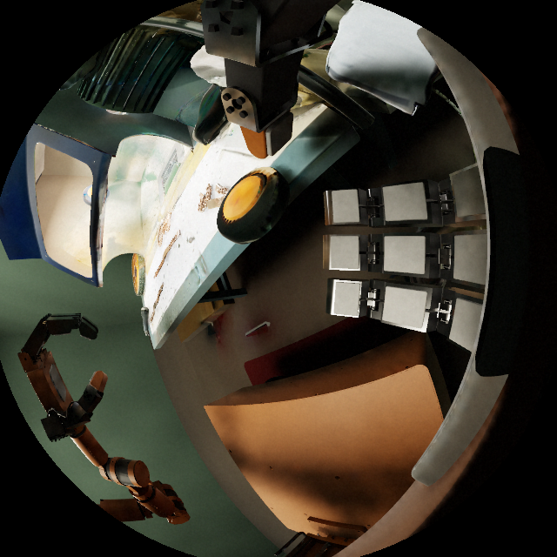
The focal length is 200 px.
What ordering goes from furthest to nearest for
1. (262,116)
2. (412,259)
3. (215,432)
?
(215,432) → (412,259) → (262,116)

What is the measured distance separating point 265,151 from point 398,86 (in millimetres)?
106

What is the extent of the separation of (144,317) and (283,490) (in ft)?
1.939

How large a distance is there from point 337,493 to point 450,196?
479 mm

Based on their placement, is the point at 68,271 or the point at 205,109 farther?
the point at 68,271

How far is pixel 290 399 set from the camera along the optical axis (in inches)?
10.81

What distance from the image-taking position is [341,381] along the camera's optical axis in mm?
252

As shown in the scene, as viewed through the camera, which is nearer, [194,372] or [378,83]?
[378,83]

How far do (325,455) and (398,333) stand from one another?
0.284m

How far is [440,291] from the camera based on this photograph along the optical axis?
10.6 centimetres

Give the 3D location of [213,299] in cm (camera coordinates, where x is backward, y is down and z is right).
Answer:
(-68.7, 7.6, -23.2)

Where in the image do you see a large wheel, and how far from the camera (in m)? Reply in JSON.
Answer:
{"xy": [139, 265], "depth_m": 0.461}

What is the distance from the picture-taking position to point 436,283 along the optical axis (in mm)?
379

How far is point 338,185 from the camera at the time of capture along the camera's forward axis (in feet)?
1.246

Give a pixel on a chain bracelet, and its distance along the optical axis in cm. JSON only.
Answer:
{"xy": [204, 205], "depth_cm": 24.0}

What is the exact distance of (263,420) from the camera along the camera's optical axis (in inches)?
12.48

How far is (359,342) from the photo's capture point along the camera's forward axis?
1.681 feet

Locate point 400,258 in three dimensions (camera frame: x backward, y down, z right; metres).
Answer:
(-0.123, -0.014, 0.087)

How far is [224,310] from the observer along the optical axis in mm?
894
